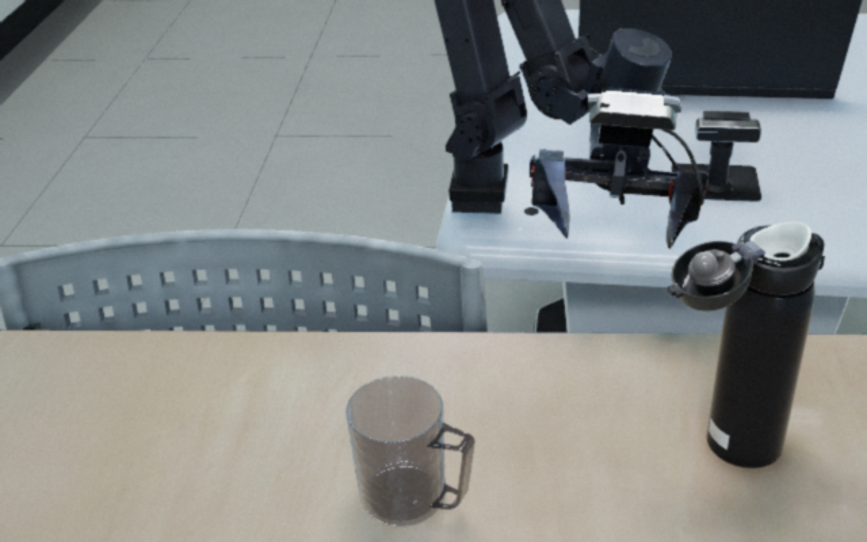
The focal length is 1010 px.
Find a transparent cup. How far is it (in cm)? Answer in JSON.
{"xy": [408, 407], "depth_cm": 84.2}
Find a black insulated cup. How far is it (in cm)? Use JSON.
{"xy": [752, 293], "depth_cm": 76.7}
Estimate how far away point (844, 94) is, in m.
1.509
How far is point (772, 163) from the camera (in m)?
1.355
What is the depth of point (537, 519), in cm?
82.5
